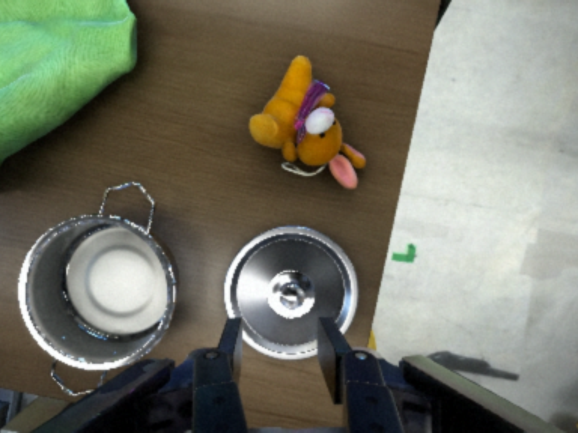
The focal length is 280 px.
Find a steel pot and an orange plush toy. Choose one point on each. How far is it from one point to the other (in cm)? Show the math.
Steel pot: pixel (79, 292), depth ≈ 20.6 cm
Orange plush toy: pixel (280, 115), depth ≈ 17.3 cm
Offset across the image ≈ 19.0 cm
Depth offset = 20.6 − 17.3 = 3.3 cm
Straight-line distance = √(offset across the image² + depth offset²) = √(19.0² + 3.3²) = 19.3 cm
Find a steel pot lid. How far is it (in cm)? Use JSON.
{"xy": [282, 280], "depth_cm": 20.1}
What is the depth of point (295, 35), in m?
0.202
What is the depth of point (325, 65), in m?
0.203
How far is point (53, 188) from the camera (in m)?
0.206
